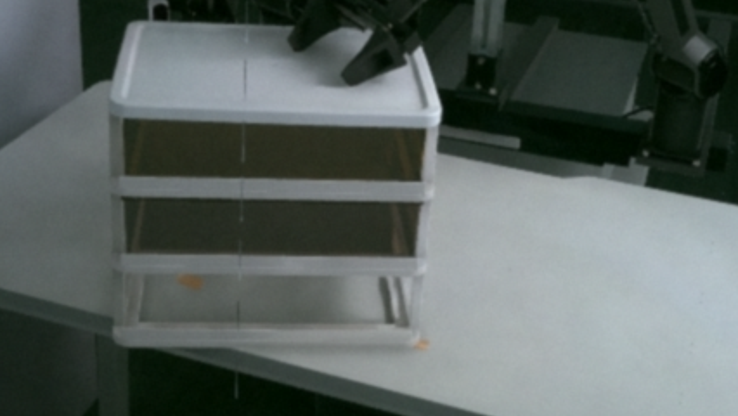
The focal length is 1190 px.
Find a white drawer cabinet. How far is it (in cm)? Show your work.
Pixel: (307, 174)
Edges: (109, 183), (434, 189)
Size in the image = √((434 - 109)² + (189 - 183)²) = 325 px
Actual size ≈ 33.4 cm
Distance = focal length × actual size / size in the image = 1190 × 33.4 / 325 = 122.3 cm
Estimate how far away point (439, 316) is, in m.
1.377
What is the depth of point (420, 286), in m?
1.312
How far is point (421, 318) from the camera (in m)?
1.372
